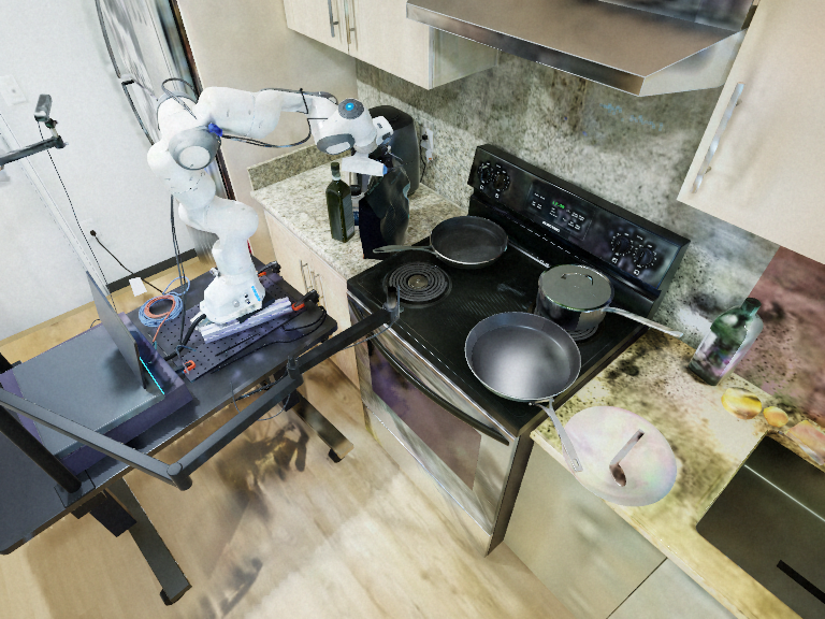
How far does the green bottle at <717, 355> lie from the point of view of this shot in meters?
1.35

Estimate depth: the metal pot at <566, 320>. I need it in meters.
1.45

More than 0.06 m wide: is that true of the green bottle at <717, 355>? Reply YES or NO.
YES

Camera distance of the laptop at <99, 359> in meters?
1.50

